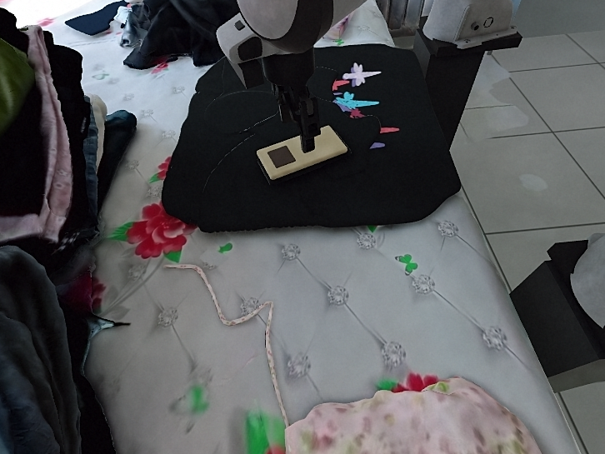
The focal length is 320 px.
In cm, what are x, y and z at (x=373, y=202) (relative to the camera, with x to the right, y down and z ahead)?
(12.1, -4.2, 54.3)

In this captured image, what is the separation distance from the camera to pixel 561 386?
599 millimetres

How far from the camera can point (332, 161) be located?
60.2cm

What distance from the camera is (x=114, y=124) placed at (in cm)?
71.6

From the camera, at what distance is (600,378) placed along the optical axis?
53.7 cm

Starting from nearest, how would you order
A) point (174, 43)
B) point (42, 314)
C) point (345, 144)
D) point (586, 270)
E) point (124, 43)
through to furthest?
point (42, 314), point (586, 270), point (345, 144), point (174, 43), point (124, 43)

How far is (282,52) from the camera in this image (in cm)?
41.3

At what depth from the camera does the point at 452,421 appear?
31.5cm

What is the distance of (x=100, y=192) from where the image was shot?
0.64 metres

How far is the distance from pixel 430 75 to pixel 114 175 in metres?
0.81

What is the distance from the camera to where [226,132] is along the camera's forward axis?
0.68 meters

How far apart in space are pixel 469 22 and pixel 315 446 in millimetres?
919

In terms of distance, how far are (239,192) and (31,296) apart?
324 mm

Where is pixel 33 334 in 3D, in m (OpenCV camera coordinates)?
(-0.277, 0.111, 0.334)

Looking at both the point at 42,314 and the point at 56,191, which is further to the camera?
the point at 56,191

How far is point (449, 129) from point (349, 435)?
963mm

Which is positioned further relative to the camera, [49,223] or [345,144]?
[345,144]
